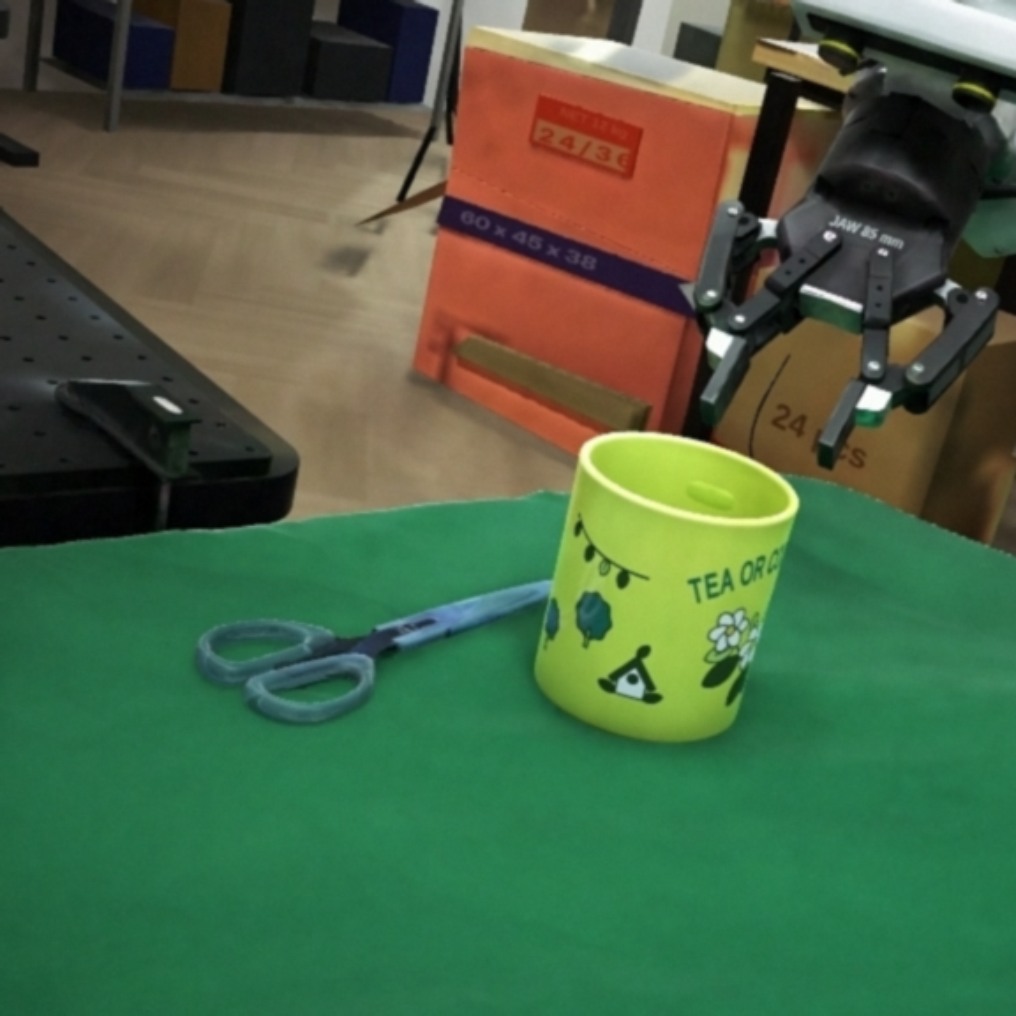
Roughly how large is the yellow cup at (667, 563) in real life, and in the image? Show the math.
Actual size ≈ 12.5 cm
Endpoints: (624, 737), (698, 441)
Size in pixels = √((698 - 624)² + (737 - 441)²) = 305 px
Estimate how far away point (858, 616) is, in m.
0.764
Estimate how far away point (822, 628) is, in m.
0.742
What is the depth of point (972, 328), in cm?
71.2
